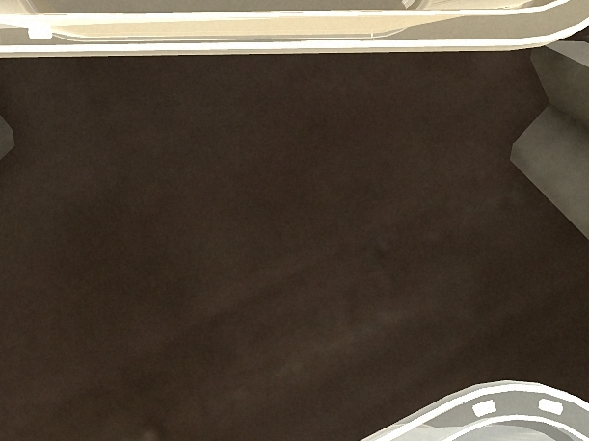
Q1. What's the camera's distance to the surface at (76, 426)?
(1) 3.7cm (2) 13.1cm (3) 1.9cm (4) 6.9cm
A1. (2)

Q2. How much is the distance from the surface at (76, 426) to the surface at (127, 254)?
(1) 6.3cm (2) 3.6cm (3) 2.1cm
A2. (2)

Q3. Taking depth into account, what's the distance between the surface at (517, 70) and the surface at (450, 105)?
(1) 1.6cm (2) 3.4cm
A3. (1)

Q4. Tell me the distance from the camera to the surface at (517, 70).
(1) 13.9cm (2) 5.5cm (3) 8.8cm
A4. (1)

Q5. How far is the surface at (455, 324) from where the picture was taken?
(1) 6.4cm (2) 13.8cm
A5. (2)

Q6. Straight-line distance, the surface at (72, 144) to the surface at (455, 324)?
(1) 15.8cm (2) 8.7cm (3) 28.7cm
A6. (2)

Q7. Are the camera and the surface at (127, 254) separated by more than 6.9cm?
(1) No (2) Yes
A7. (2)

